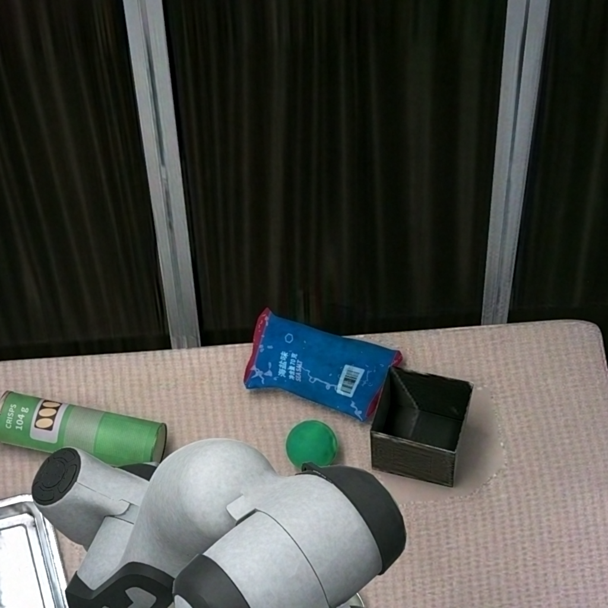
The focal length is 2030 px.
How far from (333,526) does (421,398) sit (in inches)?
33.96

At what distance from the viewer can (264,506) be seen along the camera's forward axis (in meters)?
1.786

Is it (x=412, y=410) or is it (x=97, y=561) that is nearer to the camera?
(x=97, y=561)

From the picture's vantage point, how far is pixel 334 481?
1782mm

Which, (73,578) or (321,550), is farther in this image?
(73,578)

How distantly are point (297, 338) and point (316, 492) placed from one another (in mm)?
882

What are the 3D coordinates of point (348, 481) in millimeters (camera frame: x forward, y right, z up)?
(1782, 39, -155)

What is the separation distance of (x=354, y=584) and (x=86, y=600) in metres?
0.407

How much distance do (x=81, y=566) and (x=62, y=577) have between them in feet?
1.231

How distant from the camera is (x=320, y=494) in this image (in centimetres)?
177.4

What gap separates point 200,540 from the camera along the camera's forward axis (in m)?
1.831

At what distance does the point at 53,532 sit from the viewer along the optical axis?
2521 millimetres

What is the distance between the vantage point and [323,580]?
1744mm

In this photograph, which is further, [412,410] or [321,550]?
[412,410]

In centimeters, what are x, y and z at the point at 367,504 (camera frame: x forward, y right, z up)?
(176.8, 5.5, -17.5)

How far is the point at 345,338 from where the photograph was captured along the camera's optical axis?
2.663 metres

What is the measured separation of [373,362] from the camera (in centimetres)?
263.8
